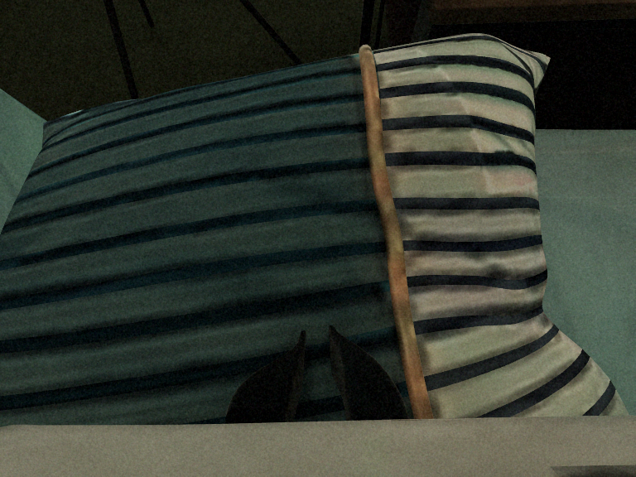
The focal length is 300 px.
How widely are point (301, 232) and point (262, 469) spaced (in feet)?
0.391

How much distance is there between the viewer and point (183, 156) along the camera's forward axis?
0.201 metres

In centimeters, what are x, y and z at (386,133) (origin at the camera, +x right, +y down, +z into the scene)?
(4.3, -6.6, 18.8)

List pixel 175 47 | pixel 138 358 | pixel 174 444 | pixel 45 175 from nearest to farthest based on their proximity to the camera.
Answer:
1. pixel 174 444
2. pixel 138 358
3. pixel 45 175
4. pixel 175 47

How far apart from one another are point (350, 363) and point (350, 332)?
4.2 cm

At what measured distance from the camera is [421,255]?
0.175 meters

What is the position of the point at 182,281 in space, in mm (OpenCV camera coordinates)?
(-77, 25, 170)

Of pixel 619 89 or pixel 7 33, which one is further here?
pixel 7 33

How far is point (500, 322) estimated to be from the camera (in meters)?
0.188

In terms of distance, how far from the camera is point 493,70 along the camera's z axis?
0.210m

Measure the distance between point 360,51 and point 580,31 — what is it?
1.766 feet

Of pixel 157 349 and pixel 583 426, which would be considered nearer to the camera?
pixel 583 426

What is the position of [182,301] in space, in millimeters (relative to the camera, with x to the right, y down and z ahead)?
(-75, 35, 167)

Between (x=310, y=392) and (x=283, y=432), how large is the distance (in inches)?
3.18

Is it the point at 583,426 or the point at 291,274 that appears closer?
the point at 583,426

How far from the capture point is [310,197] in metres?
0.179

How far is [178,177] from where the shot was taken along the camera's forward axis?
0.194m

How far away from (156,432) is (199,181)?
5.69 inches

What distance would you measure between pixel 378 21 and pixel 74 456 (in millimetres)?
563

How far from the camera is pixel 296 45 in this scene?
1.018 m

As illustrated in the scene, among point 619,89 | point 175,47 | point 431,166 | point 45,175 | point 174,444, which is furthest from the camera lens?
point 175,47

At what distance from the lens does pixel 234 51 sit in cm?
101.9

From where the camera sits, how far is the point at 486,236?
0.191m
